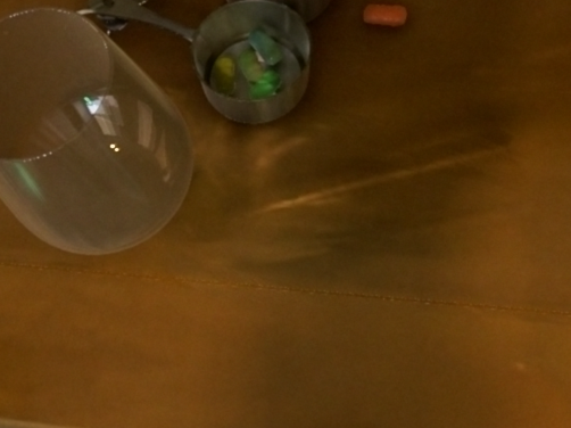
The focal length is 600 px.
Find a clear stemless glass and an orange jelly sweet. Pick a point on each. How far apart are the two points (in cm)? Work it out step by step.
Clear stemless glass: at (108, 161), depth ≈ 23.6 cm
Orange jelly sweet: at (387, 17), depth ≈ 33.9 cm
Gap in the image plane ≈ 16.1 cm
Depth gap = 33.9 - 23.6 = 10.3 cm
Total distance = √(gap in the image plane² + depth gap²) = √(16.1² + 10.3²) = 19.1 cm
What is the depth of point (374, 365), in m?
0.287
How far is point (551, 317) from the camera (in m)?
0.284
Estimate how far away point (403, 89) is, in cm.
33.2
